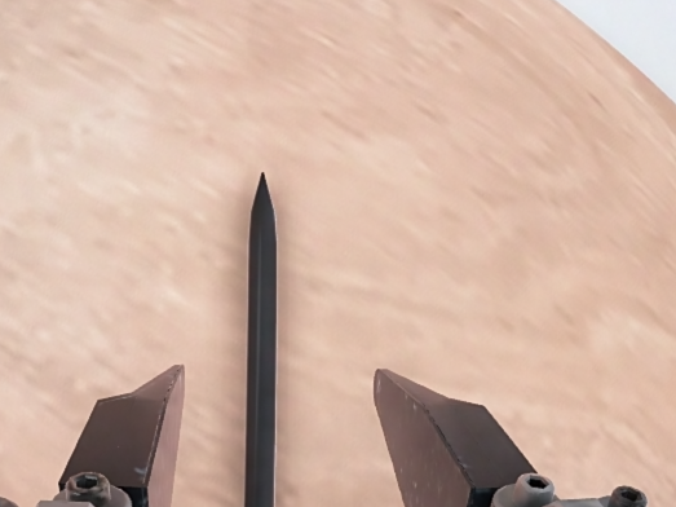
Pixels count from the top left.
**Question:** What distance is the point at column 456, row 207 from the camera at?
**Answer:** roughly 209 mm

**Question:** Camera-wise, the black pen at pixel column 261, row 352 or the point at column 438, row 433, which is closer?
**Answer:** the point at column 438, row 433

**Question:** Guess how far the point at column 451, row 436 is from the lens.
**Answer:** roughly 91 mm

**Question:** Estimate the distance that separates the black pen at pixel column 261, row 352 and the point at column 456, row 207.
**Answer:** roughly 85 mm

